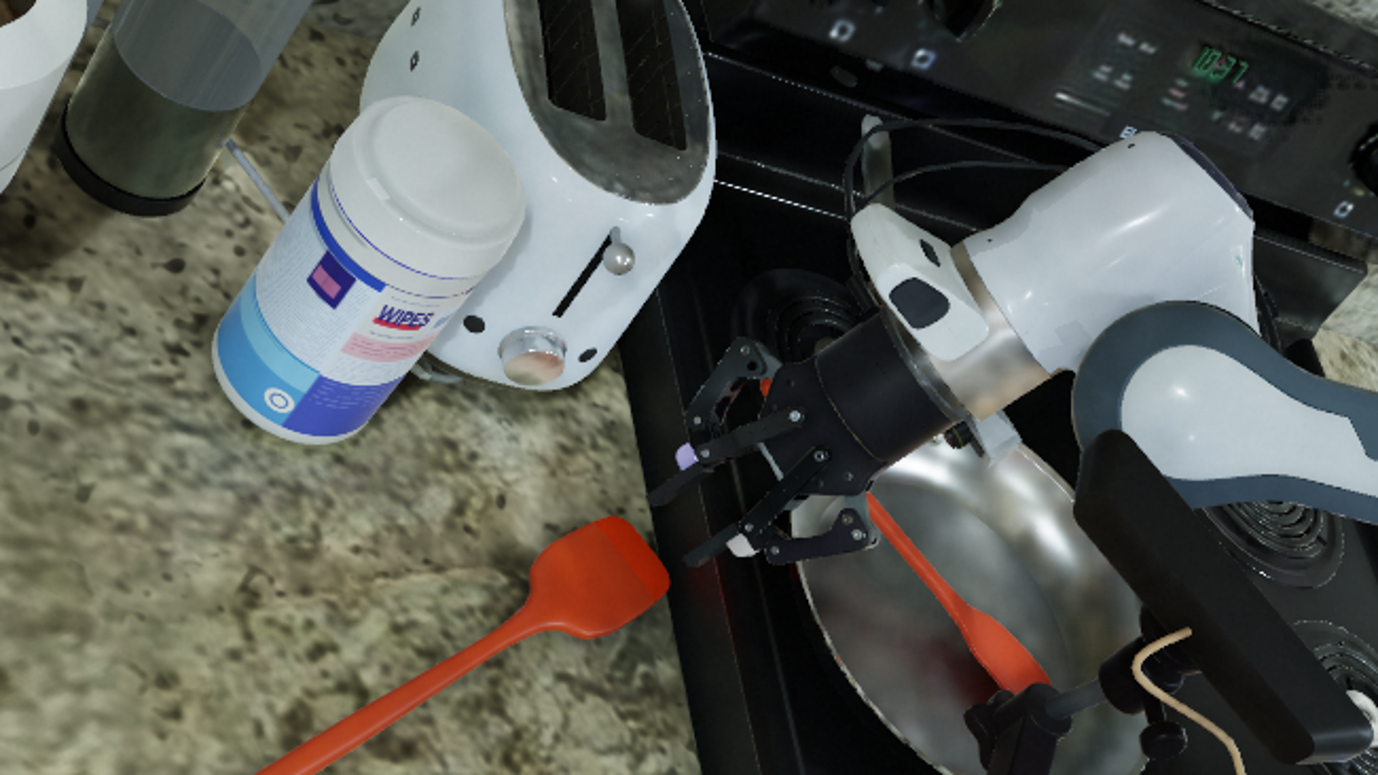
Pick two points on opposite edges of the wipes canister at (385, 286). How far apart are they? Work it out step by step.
Actual size ≈ 10.2 cm
Opposite edges: (288, 221), (444, 325)
Size in the image = √((444 − 288)² + (325 − 221)²) = 187 px
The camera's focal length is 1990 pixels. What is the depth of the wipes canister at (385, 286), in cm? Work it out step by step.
Depth = focal length × actual size ÷ size in the image = 1990 × 10.2 ÷ 187 = 108.5 cm
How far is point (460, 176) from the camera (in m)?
1.064
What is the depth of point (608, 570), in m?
1.268
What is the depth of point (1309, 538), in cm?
167.4
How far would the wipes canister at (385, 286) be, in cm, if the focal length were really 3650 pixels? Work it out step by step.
Depth = focal length × actual size ÷ size in the image = 3650 × 10.2 ÷ 187 = 199.1 cm
